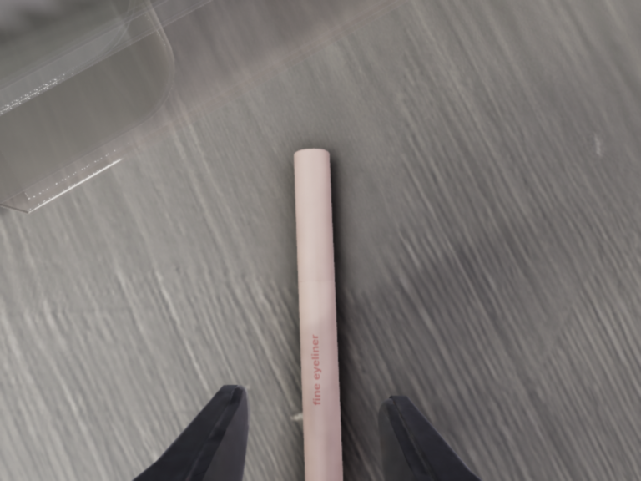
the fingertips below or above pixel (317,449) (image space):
above
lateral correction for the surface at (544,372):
right
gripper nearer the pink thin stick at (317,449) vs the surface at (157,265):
pink thin stick at (317,449)
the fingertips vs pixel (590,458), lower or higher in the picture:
higher
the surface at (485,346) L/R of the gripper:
right
